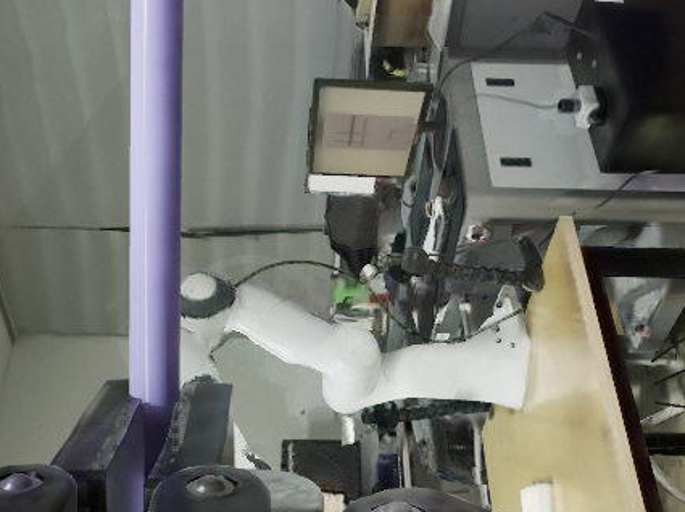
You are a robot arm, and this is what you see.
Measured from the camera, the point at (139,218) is 12.3 centimetres away.
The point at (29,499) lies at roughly 9.0 centimetres from the camera.
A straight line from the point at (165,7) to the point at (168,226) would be 2.9 centimetres long.
